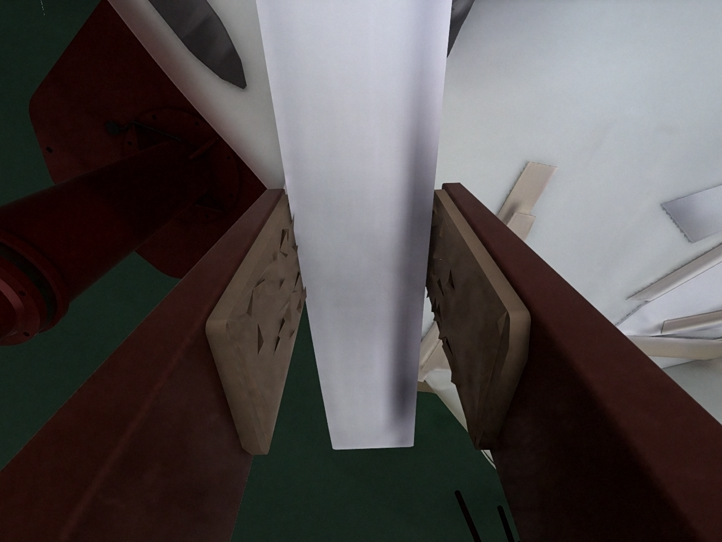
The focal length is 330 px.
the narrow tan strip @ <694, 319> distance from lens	28.4 cm
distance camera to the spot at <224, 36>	18.0 cm
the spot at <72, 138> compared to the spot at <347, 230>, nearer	the spot at <347, 230>
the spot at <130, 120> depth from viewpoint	70.1 cm
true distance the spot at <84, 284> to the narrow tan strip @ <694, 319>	64.9 cm
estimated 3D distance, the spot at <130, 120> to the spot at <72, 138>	14.4 cm
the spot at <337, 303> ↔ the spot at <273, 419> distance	3.0 cm
